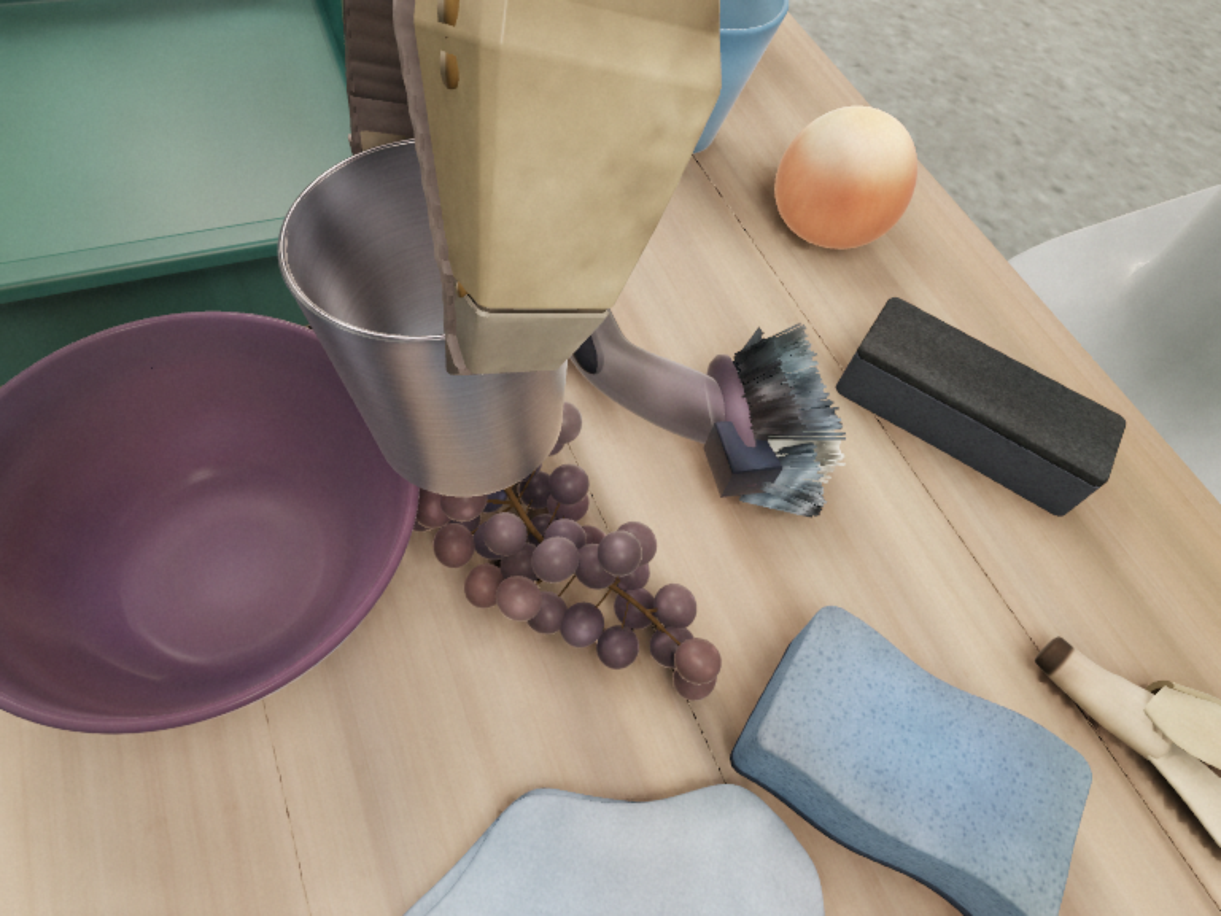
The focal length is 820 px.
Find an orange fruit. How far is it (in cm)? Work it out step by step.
Position in the image: (837, 170)
Edges: (801, 131), (894, 225)
Apparent size = sqrt((894 - 801)**2 + (225 - 131)**2) = 132 px
Real size ~ 7.4 cm
Distance from the camera = focal length * real size / apparent size = 820 * 7.4 / 132 = 46.0 cm
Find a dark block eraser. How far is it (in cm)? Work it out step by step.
Position in the image: (900, 376)
Edges: (863, 339), (1109, 477)
Apparent size = sqrt((1109 - 863)**2 + (477 - 339)**2) = 282 px
Real size ~ 12.6 cm
Distance from the camera = focal length * real size / apparent size = 820 * 12.6 / 282 = 36.6 cm
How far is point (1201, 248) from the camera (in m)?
0.614
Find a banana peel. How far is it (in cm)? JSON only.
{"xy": [1177, 711], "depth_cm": 32.4}
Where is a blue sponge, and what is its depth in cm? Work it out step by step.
Position in the image: (908, 810)
Edges: (875, 861), (973, 695)
Apparent size = sqrt((973 - 875)**2 + (861 - 695)**2) = 193 px
Real size ~ 7.0 cm
Distance from the camera = focal length * real size / apparent size = 820 * 7.0 / 193 = 29.7 cm
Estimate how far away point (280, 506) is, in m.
0.341
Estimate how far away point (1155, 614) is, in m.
0.375
